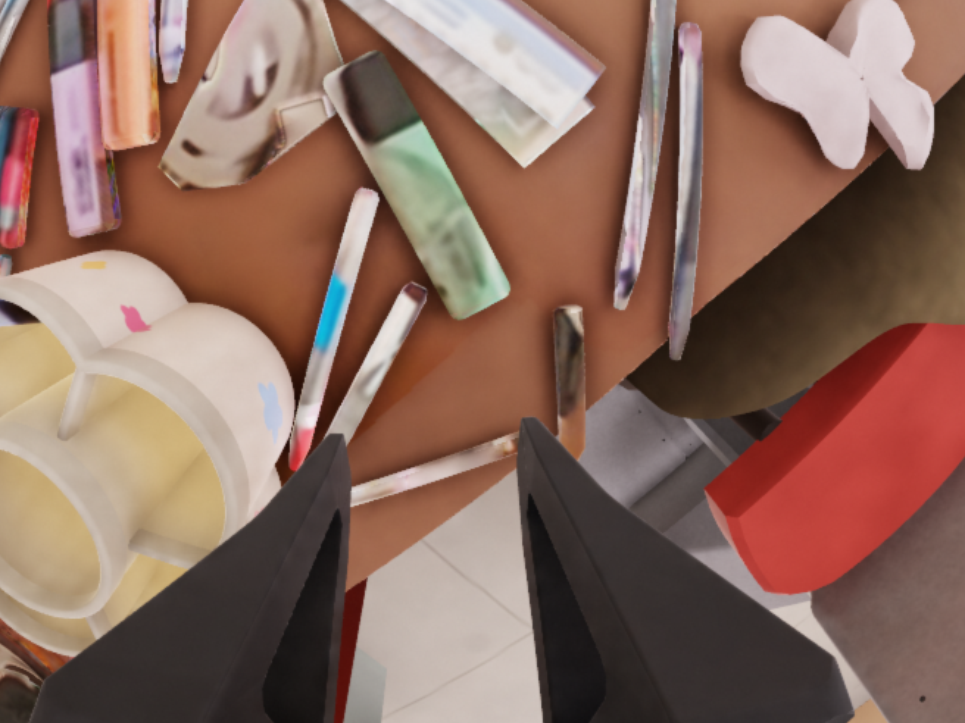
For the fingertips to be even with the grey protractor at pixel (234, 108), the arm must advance 13.4 centimetres.
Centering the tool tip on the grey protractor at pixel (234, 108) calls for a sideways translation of 7.5 centimetres left.
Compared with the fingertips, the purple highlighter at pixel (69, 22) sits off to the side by 14.8 centimetres left.
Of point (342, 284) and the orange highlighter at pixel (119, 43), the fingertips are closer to point (342, 284).
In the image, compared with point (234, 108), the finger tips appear lower.
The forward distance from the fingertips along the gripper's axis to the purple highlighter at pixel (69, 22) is 14.1 centimetres.
